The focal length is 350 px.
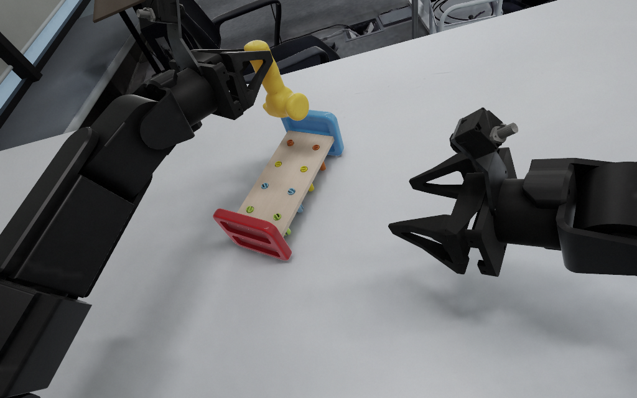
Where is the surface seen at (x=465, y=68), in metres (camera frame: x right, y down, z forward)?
(0.295, -0.261, 0.697)

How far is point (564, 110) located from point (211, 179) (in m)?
0.635

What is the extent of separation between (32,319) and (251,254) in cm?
30.2

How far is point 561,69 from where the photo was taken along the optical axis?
2.077 ft

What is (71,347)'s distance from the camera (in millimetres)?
532

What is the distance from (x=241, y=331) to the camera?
19.05 inches

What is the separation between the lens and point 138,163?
36.3 cm

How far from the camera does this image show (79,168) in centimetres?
32.6

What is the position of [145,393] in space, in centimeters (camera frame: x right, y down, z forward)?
(-23.0, 25.9, 46.4)

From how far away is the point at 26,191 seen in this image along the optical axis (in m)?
0.805

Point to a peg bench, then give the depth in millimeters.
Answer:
(285, 178), 563 millimeters

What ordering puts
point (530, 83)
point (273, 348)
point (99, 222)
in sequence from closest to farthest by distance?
point (99, 222)
point (273, 348)
point (530, 83)

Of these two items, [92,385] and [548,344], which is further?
[92,385]

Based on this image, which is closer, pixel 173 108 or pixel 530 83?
pixel 173 108

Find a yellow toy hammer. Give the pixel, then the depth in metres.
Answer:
(286, 99), 0.491 metres

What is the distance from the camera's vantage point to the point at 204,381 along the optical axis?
1.492 feet

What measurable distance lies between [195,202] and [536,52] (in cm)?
71.7

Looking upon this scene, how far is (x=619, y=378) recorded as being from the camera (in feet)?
1.175

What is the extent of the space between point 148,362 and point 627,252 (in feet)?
1.800
